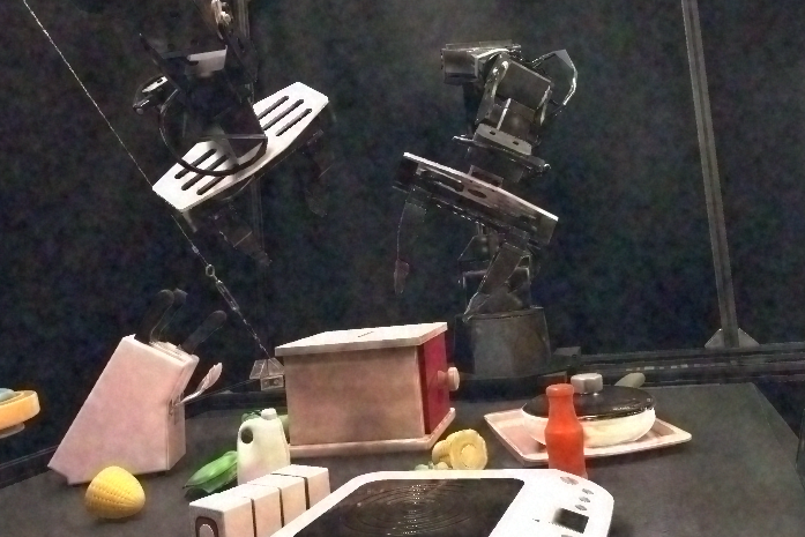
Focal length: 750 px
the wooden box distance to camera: 73cm
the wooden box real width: 17cm
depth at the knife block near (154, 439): 71cm
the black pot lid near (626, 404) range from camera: 63cm
